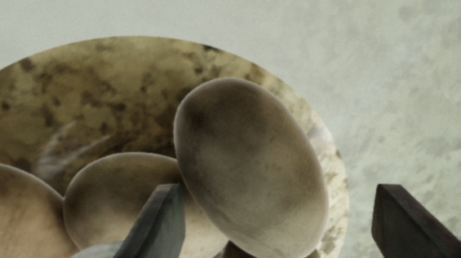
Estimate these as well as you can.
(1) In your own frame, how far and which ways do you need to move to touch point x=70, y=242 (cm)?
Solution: 8.3 left / 2.3 down / 0.5 forward
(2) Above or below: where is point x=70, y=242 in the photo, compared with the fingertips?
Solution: below
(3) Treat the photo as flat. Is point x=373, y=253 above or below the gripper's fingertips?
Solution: below
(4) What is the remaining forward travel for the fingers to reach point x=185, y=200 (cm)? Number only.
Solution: 0.9
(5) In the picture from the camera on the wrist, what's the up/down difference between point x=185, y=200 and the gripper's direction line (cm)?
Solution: 0.5 down
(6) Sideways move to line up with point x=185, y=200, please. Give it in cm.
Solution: 3.6 left
